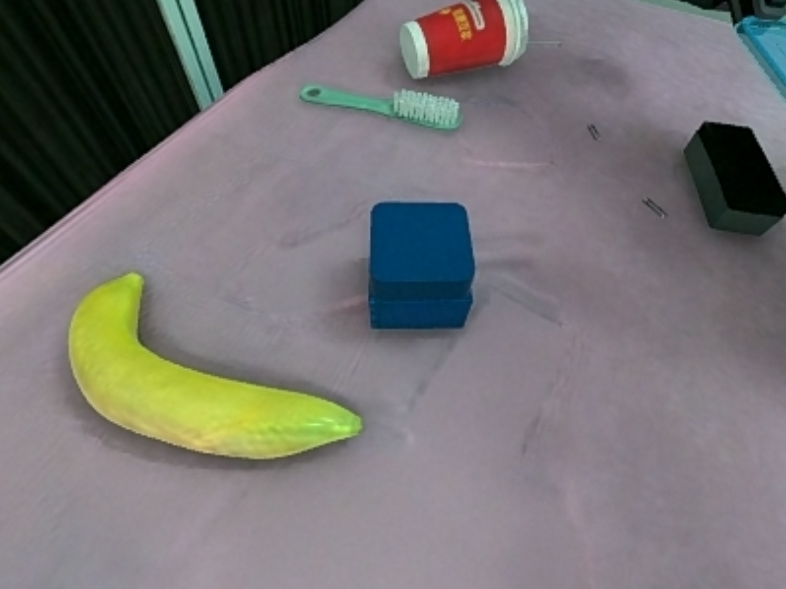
Q: Of the two, the black box at (720, 154) and the blue box at (440, 266), which one is farther back? Answer in a sentence.
A: The black box sits farther back.
Q: Of the two, the yellow banana and the green brush, which one is farther back? Answer in a sentence.
A: The green brush sits farther back.
Q: Would you say the blue box at (440, 266) is wider than 0.04m? True or false?
A: true
Q: Estimate the physical length of the black box at (720, 154) from the picture. Answer in a sentence.
A: My estimate is 0.121m.
